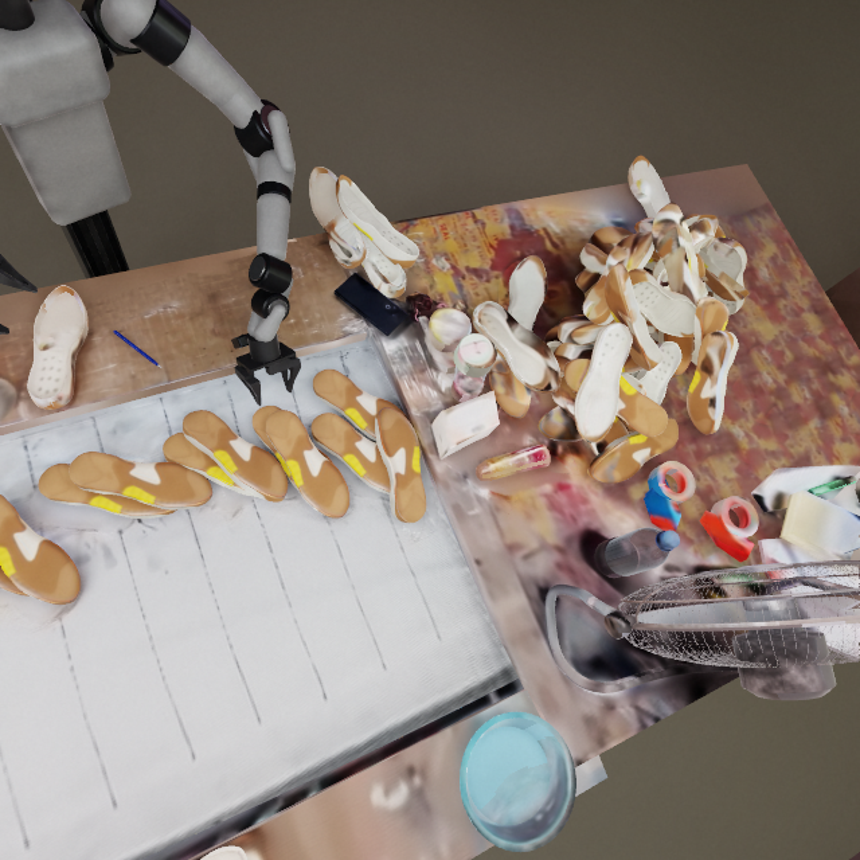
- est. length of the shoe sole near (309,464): 0.3 m.
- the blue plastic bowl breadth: 0.2 m.
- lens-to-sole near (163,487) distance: 1.2 m.
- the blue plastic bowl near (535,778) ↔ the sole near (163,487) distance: 0.9 m.
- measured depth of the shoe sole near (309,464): 1.3 m.
